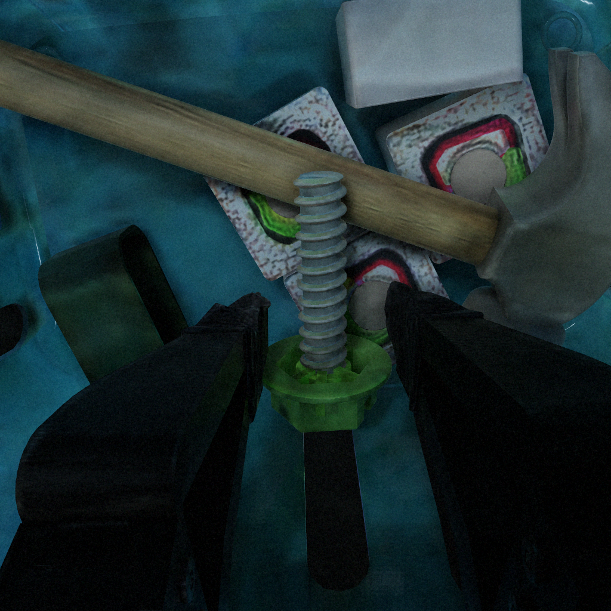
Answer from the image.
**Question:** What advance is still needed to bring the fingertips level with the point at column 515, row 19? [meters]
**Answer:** 0.015 m

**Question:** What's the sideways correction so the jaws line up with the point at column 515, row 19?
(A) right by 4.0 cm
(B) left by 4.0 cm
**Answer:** A

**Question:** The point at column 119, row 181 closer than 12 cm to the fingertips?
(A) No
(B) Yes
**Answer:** B

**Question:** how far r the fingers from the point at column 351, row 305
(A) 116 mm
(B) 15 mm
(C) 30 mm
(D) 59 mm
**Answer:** B

